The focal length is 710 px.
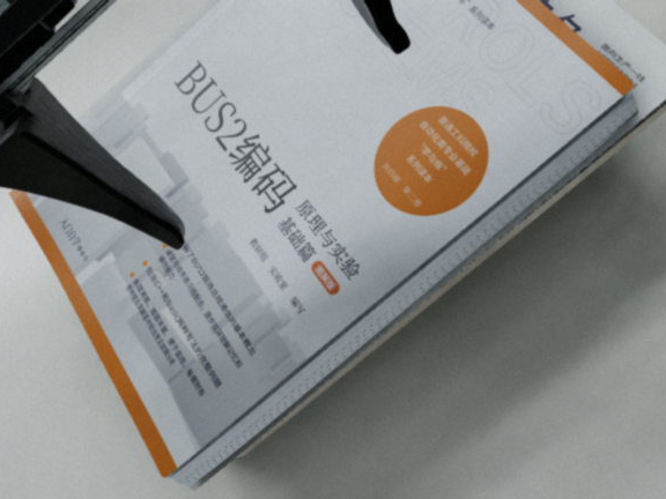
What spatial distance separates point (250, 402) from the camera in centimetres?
30.6

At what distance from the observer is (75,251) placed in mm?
365

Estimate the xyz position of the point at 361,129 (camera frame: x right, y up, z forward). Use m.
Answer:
(0.013, 0.054, 0.320)

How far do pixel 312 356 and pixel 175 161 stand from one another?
12.3cm

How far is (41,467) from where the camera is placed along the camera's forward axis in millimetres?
430

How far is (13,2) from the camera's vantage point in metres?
0.206

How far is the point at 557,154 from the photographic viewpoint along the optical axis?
0.950ft

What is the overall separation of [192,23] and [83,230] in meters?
0.127

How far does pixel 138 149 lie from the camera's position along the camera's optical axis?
36.5 centimetres

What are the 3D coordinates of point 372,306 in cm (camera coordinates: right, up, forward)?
(1.7, -2.4, 30.2)

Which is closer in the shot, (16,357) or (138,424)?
(138,424)

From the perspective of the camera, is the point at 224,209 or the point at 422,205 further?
the point at 224,209

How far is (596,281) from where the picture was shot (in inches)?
13.36

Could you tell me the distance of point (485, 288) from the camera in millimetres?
359

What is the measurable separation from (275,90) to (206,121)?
0.039m

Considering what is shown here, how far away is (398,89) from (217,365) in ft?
0.483

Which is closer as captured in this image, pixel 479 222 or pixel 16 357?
pixel 479 222
